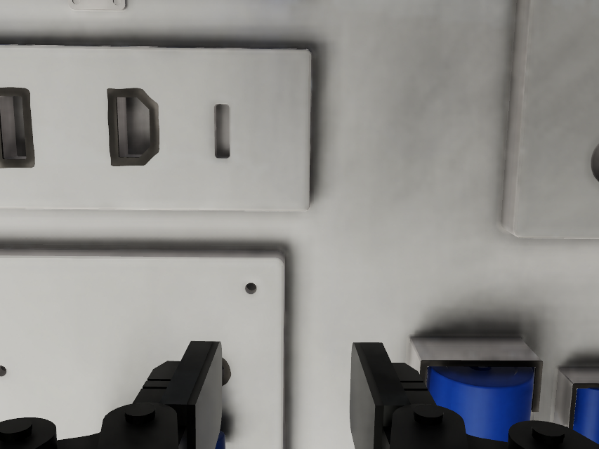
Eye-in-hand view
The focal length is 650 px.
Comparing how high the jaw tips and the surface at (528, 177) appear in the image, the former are lower.
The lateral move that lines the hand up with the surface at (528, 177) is 7.5cm to the right.
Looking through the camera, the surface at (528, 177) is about 20.0cm away.
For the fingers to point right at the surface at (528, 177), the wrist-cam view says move up.
